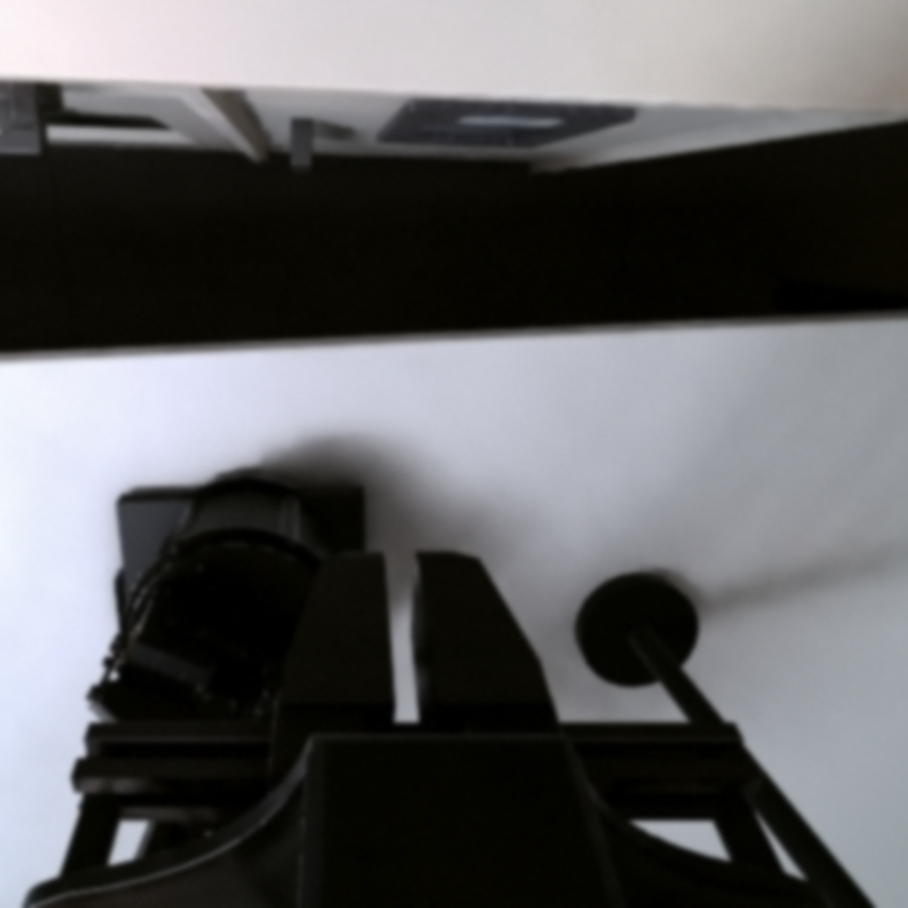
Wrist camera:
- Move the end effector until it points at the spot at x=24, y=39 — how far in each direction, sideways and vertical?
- 11.8 centimetres left, 8.9 centimetres up
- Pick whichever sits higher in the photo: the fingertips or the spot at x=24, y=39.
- the spot at x=24, y=39
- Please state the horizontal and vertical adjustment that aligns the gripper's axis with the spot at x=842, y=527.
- 28.0 centimetres right, 16.8 centimetres down
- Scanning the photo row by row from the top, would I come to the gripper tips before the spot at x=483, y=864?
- yes
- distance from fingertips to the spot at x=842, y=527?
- 41.0 centimetres
